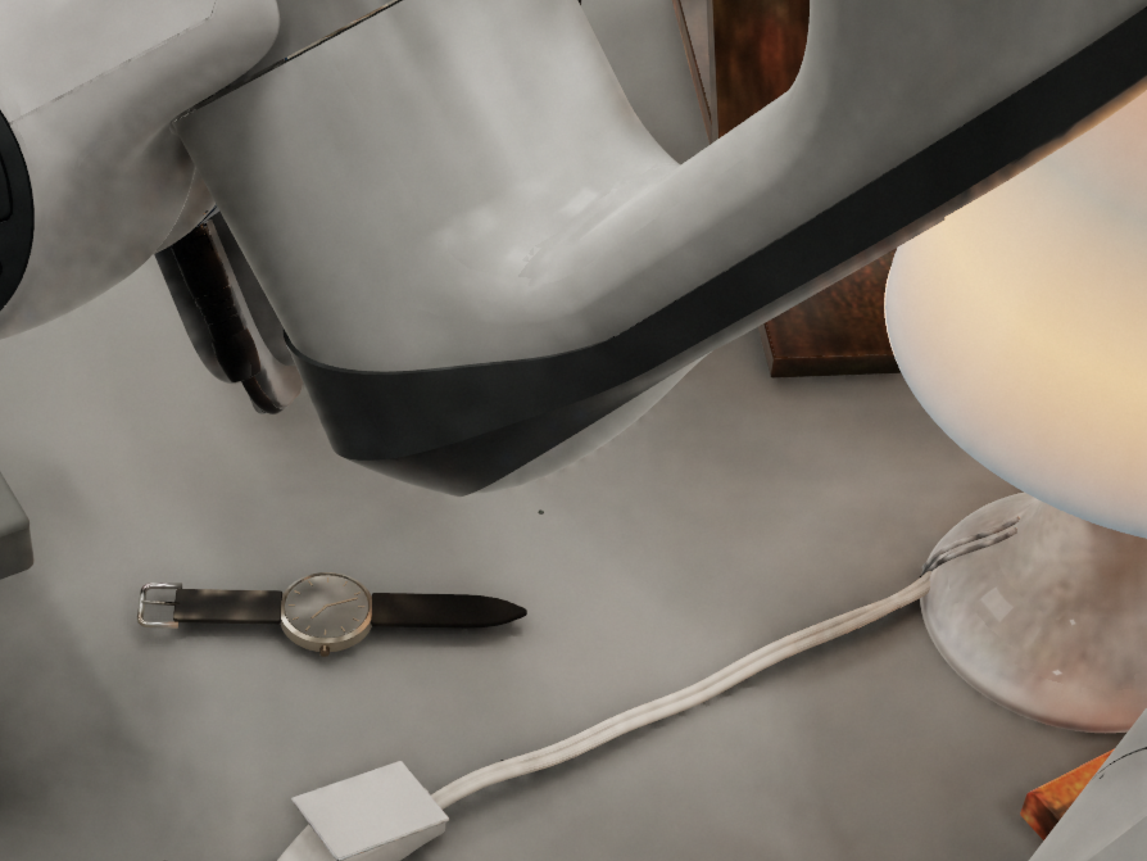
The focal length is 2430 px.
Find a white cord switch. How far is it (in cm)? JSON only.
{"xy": [357, 823], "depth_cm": 80.2}
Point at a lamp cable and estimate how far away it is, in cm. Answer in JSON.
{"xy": [465, 787], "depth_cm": 83.1}
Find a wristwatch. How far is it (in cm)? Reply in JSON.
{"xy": [334, 621], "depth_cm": 88.5}
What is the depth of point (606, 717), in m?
0.87
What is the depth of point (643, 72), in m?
1.14
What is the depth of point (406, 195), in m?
0.52
